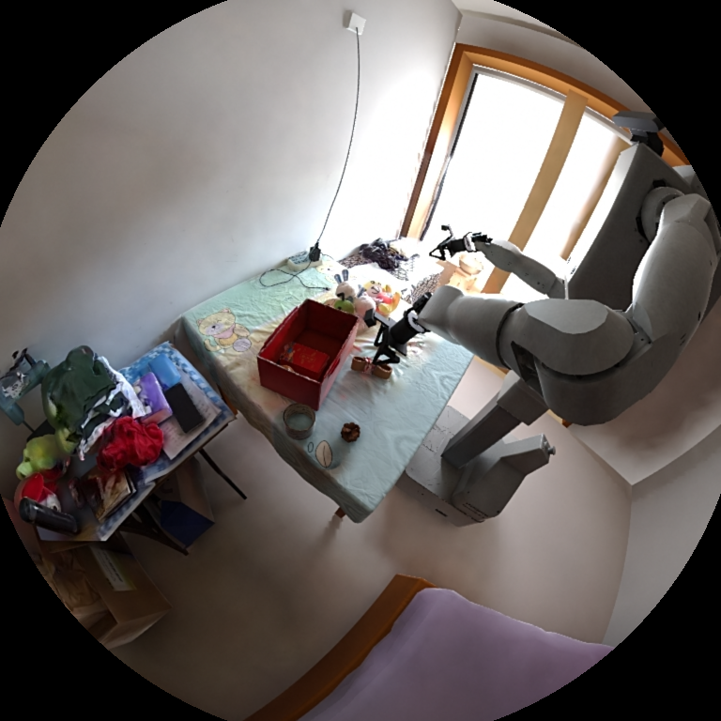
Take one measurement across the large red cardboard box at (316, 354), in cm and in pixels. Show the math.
Actual size ~ 20.9 cm
Edge pixels: (273, 331), (340, 367)
Size in pixels = sqrt((340 - 273)**2 + (367 - 331)**2) = 76 px
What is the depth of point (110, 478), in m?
0.40
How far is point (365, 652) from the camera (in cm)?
51.8
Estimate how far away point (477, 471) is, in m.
1.03
